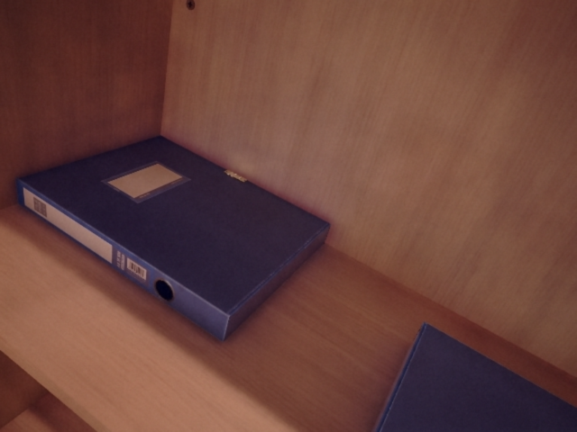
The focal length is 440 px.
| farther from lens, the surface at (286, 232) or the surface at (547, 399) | the surface at (286, 232) |
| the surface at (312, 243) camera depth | 56.1 centimeters |
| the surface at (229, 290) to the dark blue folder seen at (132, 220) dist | 14.7 centimeters |
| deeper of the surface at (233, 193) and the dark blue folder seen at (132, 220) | the surface at (233, 193) |
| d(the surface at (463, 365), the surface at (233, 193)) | 35.2 centimeters |
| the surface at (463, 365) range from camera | 43.5 centimeters |
